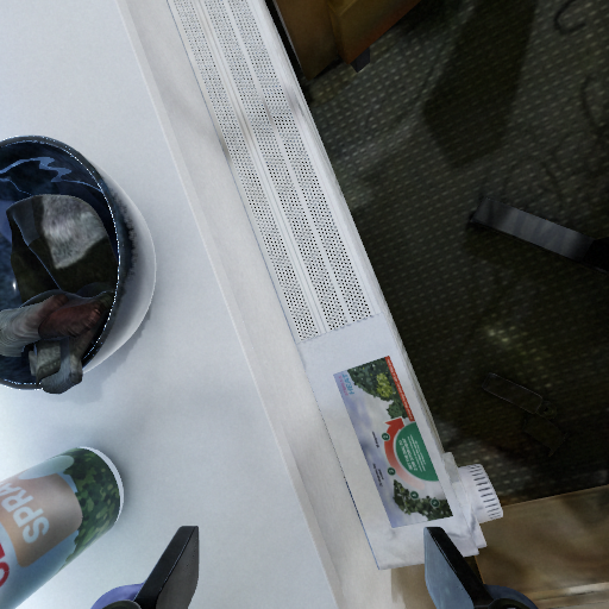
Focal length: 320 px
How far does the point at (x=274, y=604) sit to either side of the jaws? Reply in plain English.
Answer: Estimate: 0.027 m to the left.
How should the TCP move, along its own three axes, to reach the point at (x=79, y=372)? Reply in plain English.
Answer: Go 0.146 m to the left, 0.058 m up and 0.065 m forward.
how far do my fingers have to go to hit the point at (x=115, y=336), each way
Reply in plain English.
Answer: The move is 0.134 m to the left, 0.082 m up and 0.083 m forward.
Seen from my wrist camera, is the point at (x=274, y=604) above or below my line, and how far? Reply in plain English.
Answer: Roughly 0.136 m down.
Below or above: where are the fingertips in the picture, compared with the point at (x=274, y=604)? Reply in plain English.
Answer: In the picture, the fingertips are above the point at (x=274, y=604).
